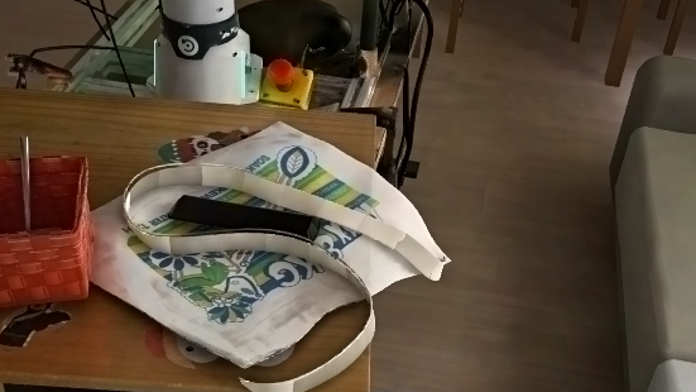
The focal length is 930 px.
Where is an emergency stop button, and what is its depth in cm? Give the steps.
Location: (283, 90)
Opposite edges: (264, 79), (313, 89)
Apparent span = √((313 - 264)² + (89 - 79)²) = 50 px
True span ≈ 8.4 cm
Distance from the camera = focal length · true span / apparent span = 930 · 8.4 / 50 = 156.2 cm
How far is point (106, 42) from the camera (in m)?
1.707
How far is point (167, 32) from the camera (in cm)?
142.8
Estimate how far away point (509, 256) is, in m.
2.587
